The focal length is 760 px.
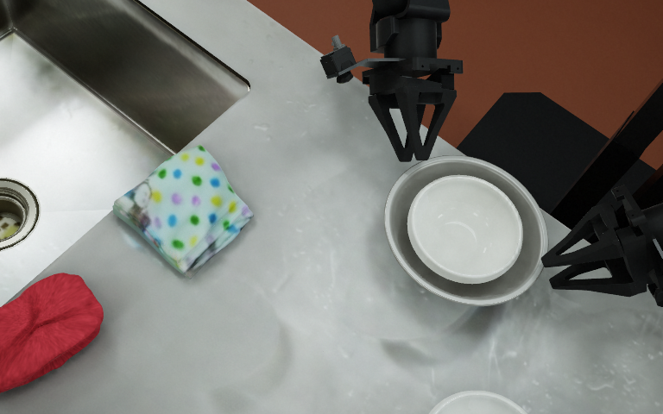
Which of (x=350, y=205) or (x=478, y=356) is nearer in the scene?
(x=478, y=356)

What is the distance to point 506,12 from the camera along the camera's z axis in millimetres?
2176

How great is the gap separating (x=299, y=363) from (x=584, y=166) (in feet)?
3.51

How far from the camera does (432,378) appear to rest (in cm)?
76.6

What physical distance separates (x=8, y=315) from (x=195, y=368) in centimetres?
17.9

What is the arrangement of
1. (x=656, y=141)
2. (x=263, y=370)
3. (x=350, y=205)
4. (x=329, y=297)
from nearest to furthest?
(x=263, y=370), (x=329, y=297), (x=350, y=205), (x=656, y=141)

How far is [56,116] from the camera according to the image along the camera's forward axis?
46.40 inches

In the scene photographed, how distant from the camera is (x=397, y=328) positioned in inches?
30.99

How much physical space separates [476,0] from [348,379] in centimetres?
166.9

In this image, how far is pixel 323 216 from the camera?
0.84 meters

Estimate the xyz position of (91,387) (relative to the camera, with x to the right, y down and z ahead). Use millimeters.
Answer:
(-225, 169, 711)

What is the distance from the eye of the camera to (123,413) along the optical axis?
2.311 ft

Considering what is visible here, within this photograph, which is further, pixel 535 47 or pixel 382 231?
pixel 535 47

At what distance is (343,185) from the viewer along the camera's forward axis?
2.829 ft

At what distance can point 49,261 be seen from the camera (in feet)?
3.49

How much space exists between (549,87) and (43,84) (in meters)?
1.36

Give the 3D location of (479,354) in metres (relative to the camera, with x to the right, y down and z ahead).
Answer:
(0.153, 0.153, 0.786)
